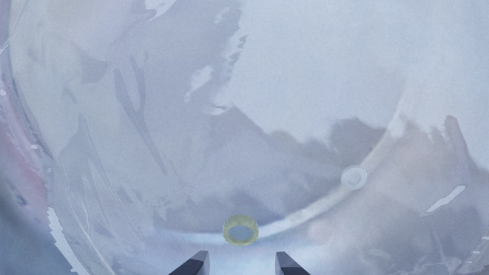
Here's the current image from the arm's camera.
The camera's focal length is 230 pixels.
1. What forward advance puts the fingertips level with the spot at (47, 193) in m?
0.008
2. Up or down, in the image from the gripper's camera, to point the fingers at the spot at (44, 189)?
up
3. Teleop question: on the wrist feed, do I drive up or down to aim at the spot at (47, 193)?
up
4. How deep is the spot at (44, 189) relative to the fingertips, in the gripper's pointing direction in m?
0.007
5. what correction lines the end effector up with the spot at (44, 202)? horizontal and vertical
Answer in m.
0.130 left, 0.011 up
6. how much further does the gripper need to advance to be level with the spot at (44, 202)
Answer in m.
0.007
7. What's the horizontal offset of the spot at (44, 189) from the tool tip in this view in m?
0.127 left
